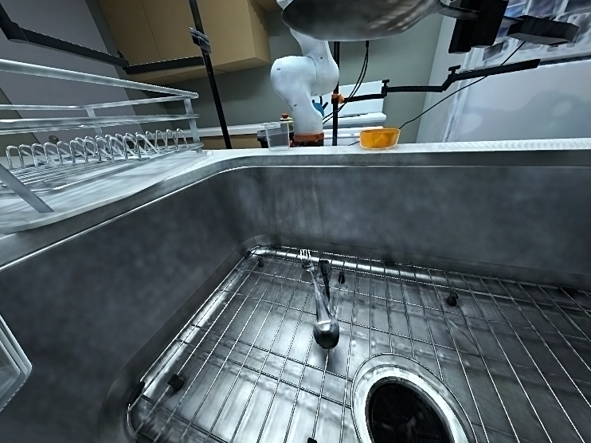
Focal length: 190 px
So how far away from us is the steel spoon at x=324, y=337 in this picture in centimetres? ~27.2 cm.
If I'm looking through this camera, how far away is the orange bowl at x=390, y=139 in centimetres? ~34.6 cm.
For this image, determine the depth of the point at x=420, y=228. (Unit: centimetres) ~35.8 cm.
